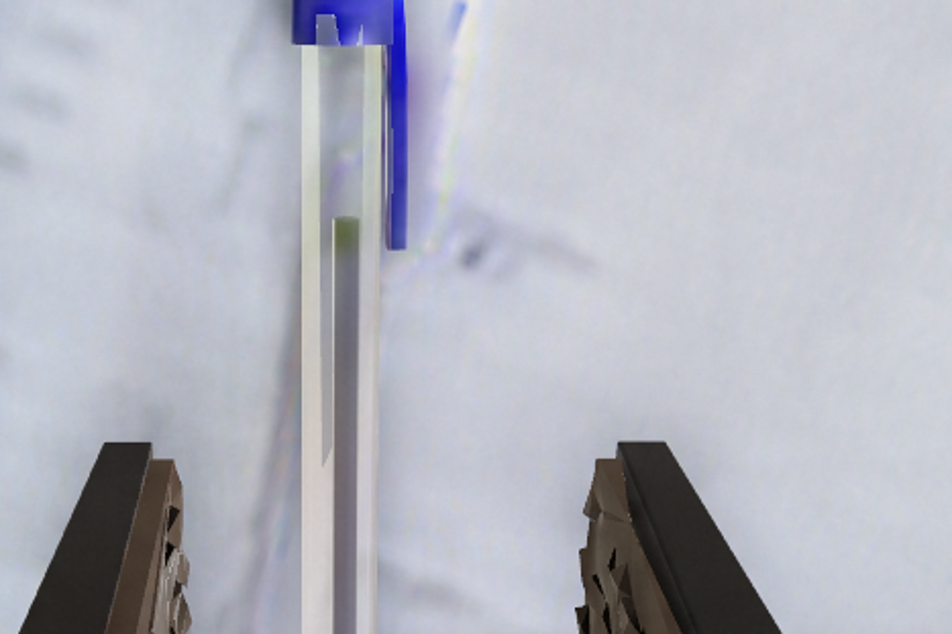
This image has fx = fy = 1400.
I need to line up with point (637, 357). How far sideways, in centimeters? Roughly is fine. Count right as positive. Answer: 3
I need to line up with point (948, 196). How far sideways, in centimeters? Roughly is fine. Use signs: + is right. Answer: 6
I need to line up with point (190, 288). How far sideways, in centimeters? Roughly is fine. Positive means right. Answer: -2
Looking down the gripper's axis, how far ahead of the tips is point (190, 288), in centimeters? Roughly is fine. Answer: 3
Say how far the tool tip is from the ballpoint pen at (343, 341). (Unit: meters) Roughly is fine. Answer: 0.03
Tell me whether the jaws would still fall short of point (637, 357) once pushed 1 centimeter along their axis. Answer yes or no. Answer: Yes.
